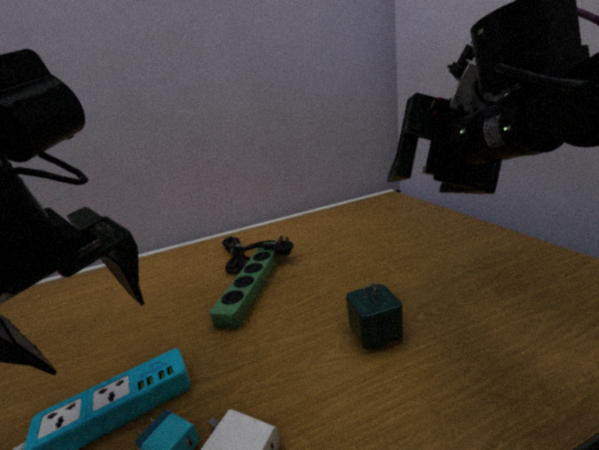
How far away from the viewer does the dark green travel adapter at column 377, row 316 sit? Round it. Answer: Approximately 36 cm
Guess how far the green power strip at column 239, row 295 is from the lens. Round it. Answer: Approximately 49 cm
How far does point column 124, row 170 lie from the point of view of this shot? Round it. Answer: Approximately 73 cm
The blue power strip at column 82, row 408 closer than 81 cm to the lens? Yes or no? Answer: Yes
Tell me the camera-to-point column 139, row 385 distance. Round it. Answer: Approximately 35 cm
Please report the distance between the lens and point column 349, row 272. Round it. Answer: Approximately 56 cm
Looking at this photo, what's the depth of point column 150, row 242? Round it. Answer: Approximately 80 cm
